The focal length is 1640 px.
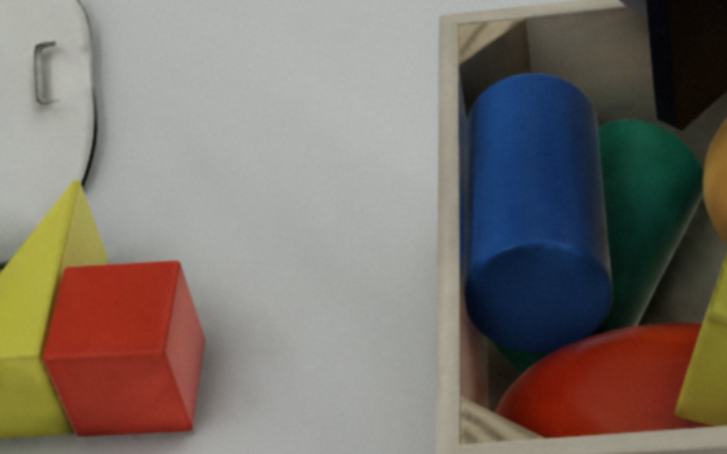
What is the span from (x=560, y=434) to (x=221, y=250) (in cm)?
14.2

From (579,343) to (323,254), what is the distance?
10.6cm

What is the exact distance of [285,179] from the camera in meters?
0.441

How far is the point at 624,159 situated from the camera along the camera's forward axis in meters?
0.375

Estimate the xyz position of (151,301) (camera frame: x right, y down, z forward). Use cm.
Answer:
(-4.9, 1.7, 37.3)

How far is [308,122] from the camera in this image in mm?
457

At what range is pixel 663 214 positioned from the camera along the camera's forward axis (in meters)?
0.371

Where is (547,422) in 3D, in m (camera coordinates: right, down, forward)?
(0.035, 0.037, 0.312)

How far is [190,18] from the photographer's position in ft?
1.647

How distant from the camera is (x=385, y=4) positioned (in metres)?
0.491

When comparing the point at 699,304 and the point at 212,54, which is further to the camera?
the point at 212,54

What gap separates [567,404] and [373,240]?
4.57 inches

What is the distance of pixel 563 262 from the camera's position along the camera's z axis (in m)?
0.318

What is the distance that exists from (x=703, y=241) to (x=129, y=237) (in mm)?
149

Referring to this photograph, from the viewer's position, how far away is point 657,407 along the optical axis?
0.310 m
